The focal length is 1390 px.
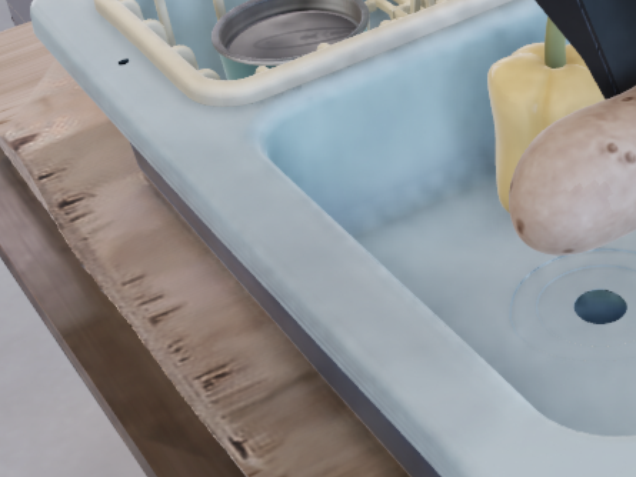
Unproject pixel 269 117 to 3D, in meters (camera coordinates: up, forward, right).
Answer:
(0.042, 0.487, -0.017)

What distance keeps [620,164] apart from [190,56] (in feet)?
0.782

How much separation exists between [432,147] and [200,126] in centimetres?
9.2

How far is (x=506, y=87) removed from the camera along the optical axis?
47.6 centimetres

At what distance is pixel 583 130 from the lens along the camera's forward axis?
33.3 cm

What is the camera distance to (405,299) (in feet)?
1.269

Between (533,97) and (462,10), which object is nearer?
(533,97)

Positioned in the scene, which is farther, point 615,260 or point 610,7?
point 615,260

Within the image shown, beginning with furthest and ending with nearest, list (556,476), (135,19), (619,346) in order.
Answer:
(135,19)
(619,346)
(556,476)

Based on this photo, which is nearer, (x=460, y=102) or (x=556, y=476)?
(x=556, y=476)

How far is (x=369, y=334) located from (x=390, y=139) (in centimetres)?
15.2

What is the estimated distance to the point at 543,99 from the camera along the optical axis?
1.542 ft

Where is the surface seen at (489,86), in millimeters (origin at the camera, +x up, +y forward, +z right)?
(53, 486, 60)

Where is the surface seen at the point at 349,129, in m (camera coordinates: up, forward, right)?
(0.040, 0.505, 0.011)

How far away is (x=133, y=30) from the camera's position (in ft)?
1.776

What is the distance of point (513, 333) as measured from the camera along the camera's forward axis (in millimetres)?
453

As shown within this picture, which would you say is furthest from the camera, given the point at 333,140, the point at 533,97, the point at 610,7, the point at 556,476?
the point at 333,140

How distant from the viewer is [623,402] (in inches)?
16.44

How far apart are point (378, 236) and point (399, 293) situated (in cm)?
12.3

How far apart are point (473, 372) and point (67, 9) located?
0.979 ft

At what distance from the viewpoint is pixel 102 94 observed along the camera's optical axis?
52.4cm

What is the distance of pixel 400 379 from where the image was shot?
35.9 cm

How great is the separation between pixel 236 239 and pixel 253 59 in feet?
0.431
